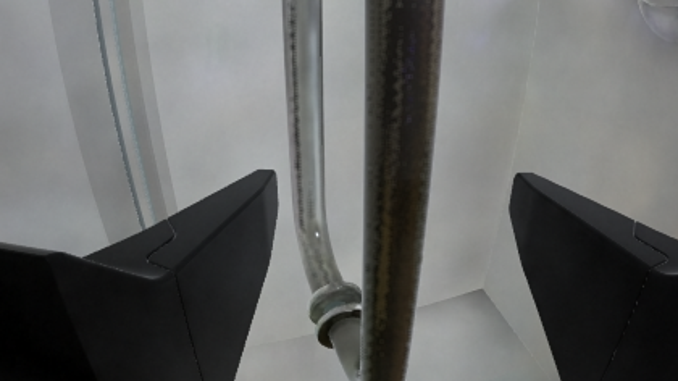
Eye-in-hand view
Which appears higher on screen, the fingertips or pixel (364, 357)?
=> The fingertips are higher in the photo.
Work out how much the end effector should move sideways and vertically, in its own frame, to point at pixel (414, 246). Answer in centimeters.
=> The alignment correction needed for pixel (414, 246) in gripper coordinates is 0.7 centimeters to the right and 2.6 centimeters down.
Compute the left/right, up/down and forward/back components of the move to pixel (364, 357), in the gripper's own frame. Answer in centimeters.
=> It's 0.5 centimeters to the left, 8.5 centimeters down and 2.7 centimeters forward in the gripper's frame.
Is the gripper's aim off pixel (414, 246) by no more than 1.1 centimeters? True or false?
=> False
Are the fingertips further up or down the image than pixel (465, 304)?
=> The fingertips are further up in the image.
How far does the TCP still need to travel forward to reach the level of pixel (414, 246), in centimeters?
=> That'd be 1.7 centimeters.
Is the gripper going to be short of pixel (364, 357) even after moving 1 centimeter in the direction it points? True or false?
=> True
